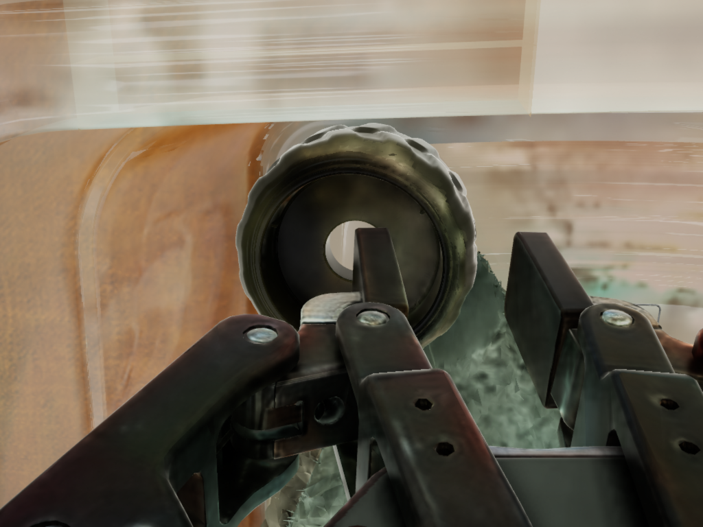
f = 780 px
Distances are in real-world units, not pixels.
the point at <450, 212> → the point at <443, 444> length - 3.6 inches
depth to the point at <450, 212> - 6.9 inches
farther item, the point at <437, 454> vs the point at <393, 326> - The point at <393, 326>
Distance (the point at <598, 477>, the point at <437, 454>) - 0.9 inches
